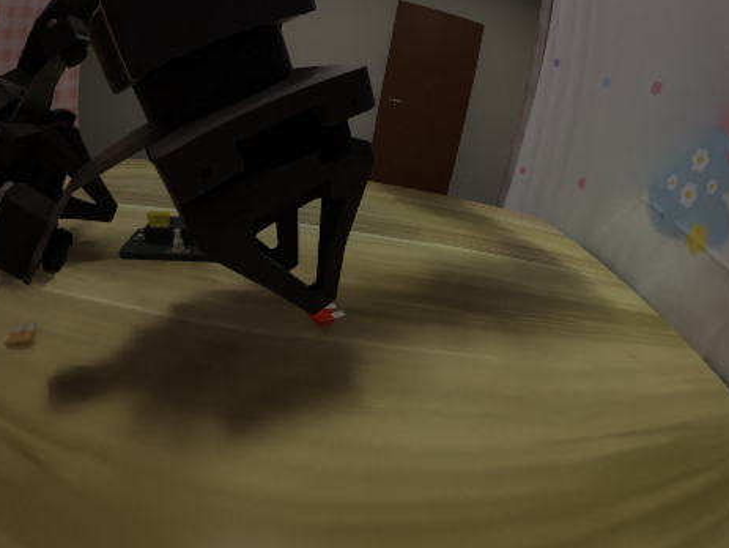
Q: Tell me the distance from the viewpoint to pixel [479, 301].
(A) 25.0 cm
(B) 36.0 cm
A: A
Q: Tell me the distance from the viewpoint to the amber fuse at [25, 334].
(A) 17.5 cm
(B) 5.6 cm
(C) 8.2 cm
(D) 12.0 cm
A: D
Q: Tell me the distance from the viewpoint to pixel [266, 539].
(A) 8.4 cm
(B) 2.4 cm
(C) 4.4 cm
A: A
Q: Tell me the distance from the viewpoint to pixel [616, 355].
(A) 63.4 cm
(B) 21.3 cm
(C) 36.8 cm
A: B
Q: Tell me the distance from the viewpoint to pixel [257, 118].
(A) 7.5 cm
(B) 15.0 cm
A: A
